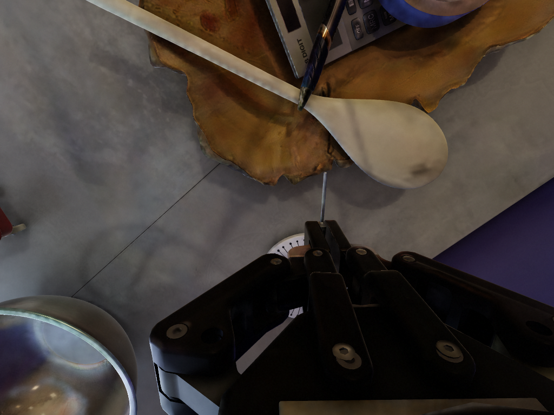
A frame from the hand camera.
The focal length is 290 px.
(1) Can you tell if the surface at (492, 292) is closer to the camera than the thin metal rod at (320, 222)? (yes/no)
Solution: yes
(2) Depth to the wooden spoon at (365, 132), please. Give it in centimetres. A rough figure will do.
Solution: ~22cm
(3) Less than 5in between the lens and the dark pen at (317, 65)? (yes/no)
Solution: no
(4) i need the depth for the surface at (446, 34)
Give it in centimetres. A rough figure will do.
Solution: ~22cm
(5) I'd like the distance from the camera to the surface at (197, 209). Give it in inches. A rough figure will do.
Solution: ~12in
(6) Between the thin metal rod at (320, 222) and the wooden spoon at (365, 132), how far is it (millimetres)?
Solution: ~98mm
